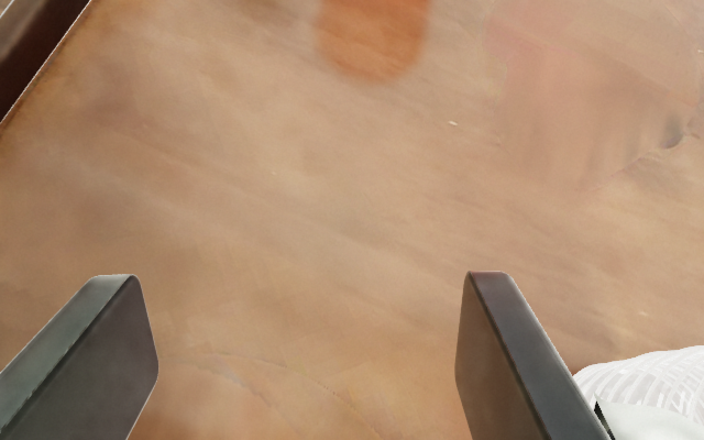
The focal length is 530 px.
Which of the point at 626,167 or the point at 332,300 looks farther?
the point at 626,167

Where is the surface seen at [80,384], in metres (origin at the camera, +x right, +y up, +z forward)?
(-0.033, -0.020, 0.064)

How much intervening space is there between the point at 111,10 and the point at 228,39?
0.058 metres

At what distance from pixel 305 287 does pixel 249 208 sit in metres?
0.042

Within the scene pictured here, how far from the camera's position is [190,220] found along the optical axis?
8.80 inches

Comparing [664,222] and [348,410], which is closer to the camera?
[348,410]

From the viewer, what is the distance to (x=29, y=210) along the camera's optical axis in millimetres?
219

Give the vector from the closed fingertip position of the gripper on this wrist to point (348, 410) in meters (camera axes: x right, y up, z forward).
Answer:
(0.006, -0.058, 0.115)

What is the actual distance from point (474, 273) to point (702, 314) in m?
0.205

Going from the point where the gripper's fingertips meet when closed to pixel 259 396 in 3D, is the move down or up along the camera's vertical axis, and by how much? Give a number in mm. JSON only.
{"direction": "down", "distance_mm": 52}

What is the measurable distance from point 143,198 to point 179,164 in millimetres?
21

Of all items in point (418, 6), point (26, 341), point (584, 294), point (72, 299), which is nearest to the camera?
point (72, 299)

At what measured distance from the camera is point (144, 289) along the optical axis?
0.212 meters

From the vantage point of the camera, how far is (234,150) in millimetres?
236

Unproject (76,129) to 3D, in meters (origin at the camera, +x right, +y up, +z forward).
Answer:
(-0.122, 0.040, 0.233)

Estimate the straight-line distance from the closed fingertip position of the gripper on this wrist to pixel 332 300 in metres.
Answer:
0.130

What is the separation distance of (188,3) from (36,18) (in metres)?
0.103

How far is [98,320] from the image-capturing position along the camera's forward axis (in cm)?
6.9

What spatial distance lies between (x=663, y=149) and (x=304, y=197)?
17.6 cm

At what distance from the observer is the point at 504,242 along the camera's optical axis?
0.233m

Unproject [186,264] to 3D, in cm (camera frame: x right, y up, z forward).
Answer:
(-6.8, -1.8, 21.7)

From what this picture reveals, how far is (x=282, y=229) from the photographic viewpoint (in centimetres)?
22.6

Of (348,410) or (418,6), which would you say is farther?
(418,6)

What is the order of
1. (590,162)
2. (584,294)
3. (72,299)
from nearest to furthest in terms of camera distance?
(72,299) → (584,294) → (590,162)

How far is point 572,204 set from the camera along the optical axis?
0.796ft

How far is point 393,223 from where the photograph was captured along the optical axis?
231 millimetres

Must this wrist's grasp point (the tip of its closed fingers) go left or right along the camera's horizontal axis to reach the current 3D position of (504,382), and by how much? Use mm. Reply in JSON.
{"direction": "right", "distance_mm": 25}
